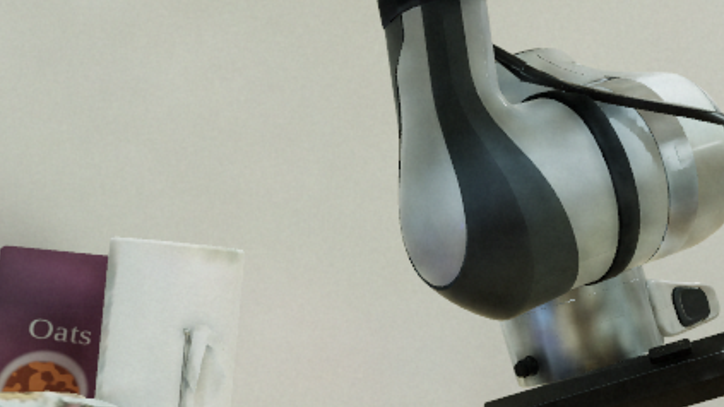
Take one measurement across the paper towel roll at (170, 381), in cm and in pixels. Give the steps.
Actual size ~ 13.8 cm
Edges: (97, 374), (232, 387)
Apparent size = sqrt((232 - 97)**2 + (387 - 374)**2) = 136 px
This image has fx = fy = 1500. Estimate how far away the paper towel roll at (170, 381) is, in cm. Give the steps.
Depth = focal length * actual size / apparent size = 1500 * 13.8 / 136 = 152.2 cm
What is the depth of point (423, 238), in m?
0.71
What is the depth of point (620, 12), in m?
2.36
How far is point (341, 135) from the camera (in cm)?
204.2
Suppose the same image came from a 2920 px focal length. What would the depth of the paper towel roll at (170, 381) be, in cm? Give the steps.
Depth = focal length * actual size / apparent size = 2920 * 13.8 / 136 = 296.3 cm
